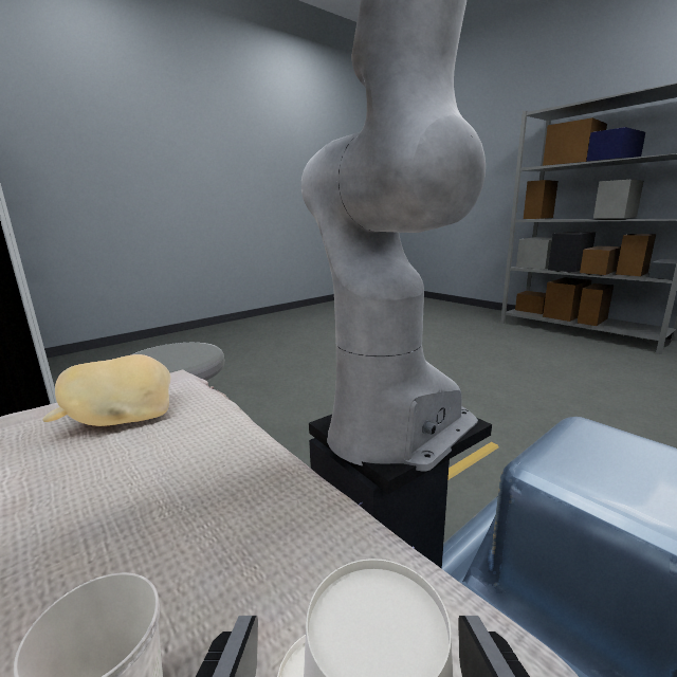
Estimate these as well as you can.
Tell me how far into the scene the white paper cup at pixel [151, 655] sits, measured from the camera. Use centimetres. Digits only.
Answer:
22.8
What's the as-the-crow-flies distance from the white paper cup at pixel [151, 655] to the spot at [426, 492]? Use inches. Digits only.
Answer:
14.9
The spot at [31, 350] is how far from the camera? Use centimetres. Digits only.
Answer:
132.8
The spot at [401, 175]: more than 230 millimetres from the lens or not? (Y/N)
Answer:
Y
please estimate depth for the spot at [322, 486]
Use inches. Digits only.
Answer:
18.5
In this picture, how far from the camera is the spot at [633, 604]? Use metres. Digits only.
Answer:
0.371
